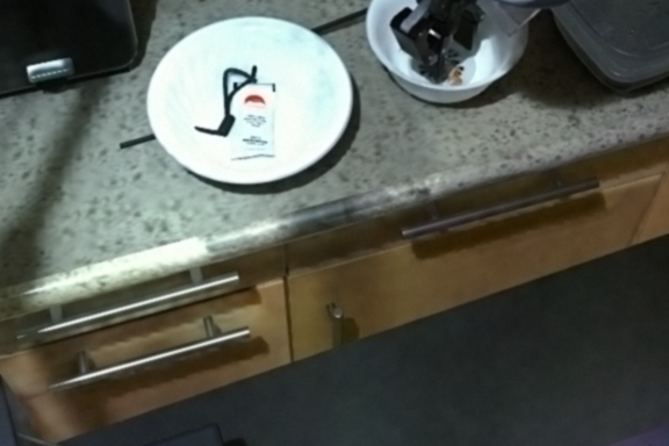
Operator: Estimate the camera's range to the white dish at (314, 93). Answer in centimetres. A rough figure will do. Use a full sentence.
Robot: The image puts the white dish at (314, 93) at a depth of 102 centimetres.
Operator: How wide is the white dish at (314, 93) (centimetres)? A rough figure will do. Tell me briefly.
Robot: The white dish at (314, 93) measures 18 centimetres across.
